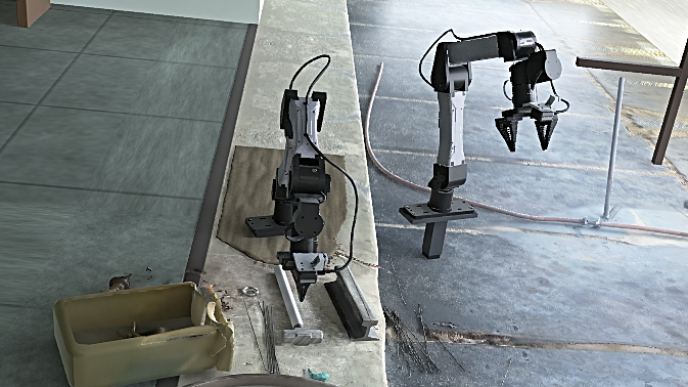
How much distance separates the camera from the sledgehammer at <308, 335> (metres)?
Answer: 1.86 m
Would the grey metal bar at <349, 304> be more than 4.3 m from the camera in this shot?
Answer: No
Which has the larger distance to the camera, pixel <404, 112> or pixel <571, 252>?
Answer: Pixel <404, 112>
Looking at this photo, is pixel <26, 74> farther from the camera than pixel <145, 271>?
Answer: Yes
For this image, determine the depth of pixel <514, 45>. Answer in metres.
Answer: 2.16 m
